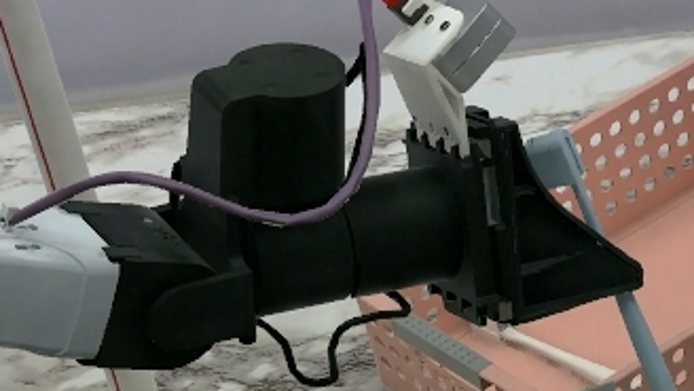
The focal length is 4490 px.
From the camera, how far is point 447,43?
213.4 centimetres

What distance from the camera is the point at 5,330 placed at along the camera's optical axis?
207.3 cm

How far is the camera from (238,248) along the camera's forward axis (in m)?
2.115

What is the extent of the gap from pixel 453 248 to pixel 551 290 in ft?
0.218

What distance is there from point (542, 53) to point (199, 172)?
29.08 inches

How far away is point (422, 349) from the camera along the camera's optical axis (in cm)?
246.3

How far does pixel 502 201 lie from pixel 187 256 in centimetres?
16.3

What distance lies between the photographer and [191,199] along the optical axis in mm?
2140

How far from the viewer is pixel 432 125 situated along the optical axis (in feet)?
7.155

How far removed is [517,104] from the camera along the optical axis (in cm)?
278.7

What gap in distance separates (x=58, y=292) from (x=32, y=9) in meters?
0.296

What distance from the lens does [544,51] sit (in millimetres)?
2831

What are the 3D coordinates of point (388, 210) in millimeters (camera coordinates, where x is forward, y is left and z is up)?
(2151, -20, -7)

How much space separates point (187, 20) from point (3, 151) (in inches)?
5.67

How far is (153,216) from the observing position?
2.142 meters

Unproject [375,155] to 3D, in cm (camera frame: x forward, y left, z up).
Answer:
(276.9, -1.8, 2.5)

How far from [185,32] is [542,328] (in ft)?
1.320

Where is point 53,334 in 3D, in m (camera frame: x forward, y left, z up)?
(2.081, 0.136, -0.065)
